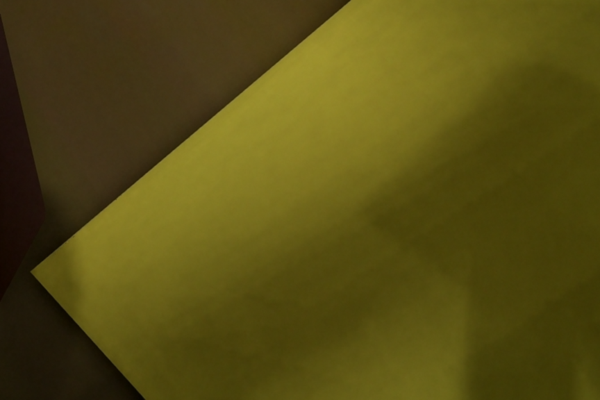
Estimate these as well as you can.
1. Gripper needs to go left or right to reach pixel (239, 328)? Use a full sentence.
To line up with pixel (239, 328), the gripper must shift left.
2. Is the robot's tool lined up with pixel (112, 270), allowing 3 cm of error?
No.
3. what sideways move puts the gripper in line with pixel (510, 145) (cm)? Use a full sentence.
For the fingers to line up with pixel (510, 145), the hand should shift 2.3 cm to the right.
